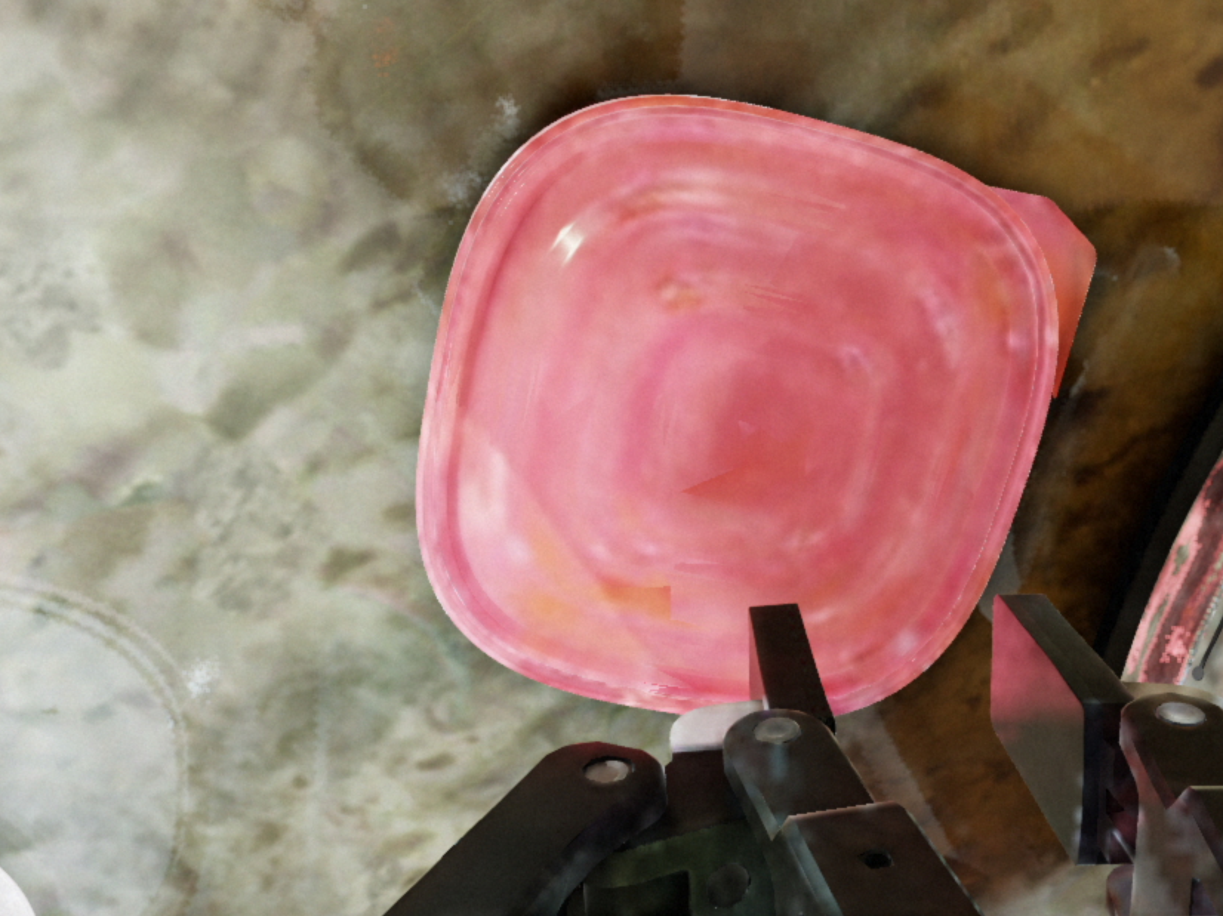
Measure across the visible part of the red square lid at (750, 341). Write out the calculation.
Physical size ≈ 15.7 cm
Edges: (643, 708), (816, 120)
Apparent size = √((816 - 643)² + (708 - 120)²) = 613 px
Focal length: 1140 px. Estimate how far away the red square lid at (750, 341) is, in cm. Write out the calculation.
Distance = focal length · physical size / apparent size = 1140 · 15.7 / 613 = 29.2 cm
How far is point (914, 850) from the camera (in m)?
0.094
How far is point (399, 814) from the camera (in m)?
0.329
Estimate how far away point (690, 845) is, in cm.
11.6
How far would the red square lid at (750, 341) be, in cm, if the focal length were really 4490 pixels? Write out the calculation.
Distance = focal length · physical size / apparent size = 4490 · 15.7 / 613 = 115.0 cm
